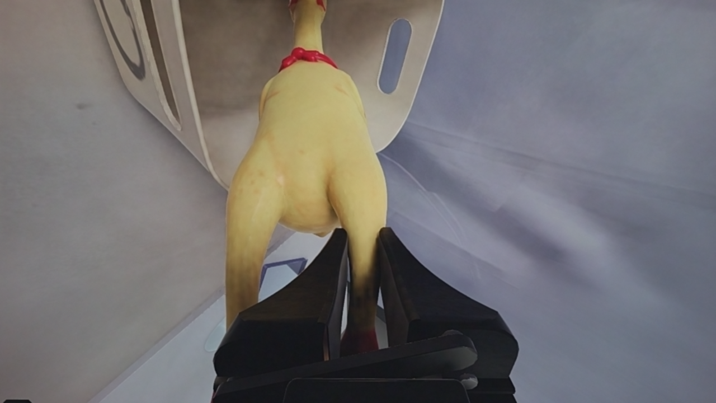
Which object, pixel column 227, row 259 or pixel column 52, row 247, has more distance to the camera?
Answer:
Pixel column 52, row 247
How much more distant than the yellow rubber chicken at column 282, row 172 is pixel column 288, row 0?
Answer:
About 13.3 cm
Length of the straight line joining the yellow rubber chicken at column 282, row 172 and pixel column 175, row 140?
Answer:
About 19.1 cm
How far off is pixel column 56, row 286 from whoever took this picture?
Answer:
About 23.3 cm
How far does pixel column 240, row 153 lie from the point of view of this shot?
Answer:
About 21.7 cm
